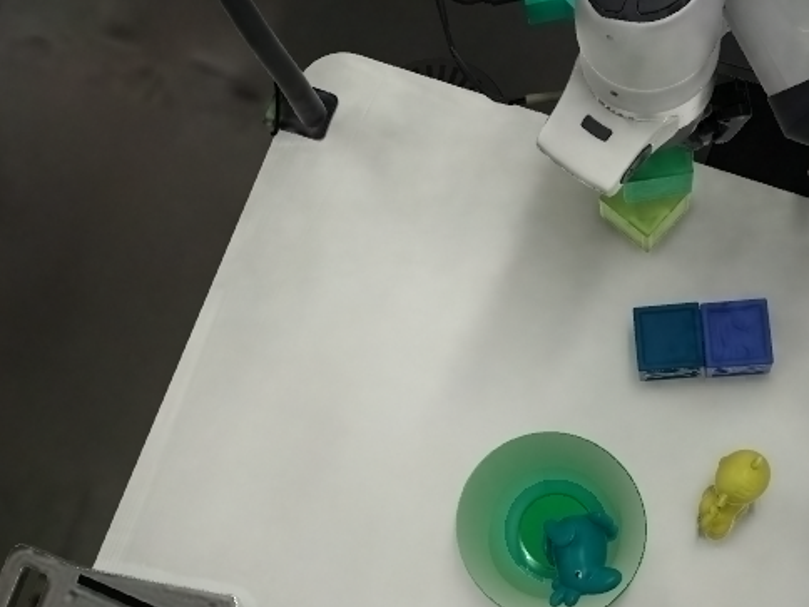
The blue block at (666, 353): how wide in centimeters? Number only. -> 5.4
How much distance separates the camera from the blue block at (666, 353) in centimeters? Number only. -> 115.4
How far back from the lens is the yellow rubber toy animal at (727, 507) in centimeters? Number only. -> 112.9
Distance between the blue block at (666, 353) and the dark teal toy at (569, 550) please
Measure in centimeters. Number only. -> 18.1
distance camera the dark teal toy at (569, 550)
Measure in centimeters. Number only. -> 113.2
